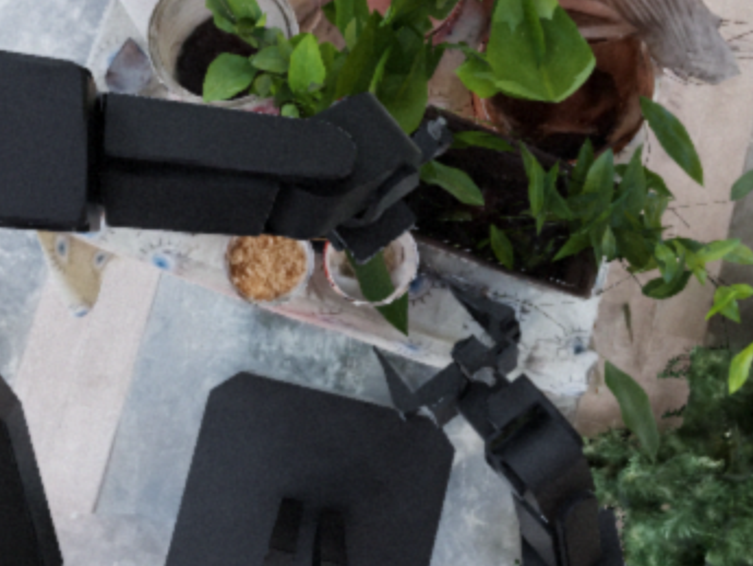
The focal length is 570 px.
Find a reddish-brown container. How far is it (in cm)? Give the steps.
Pixel: (627, 60)
Edges: (615, 39), (631, 131)
Size in the image = √((631 - 615)² + (131 - 39)²) = 93 px
Real size ≈ 12.2 cm
Depth = focal length · real size / size in the image = 570 · 12.2 / 93 = 74.8 cm
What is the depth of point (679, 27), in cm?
76.7
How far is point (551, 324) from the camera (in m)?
0.82
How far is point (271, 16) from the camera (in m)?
0.71
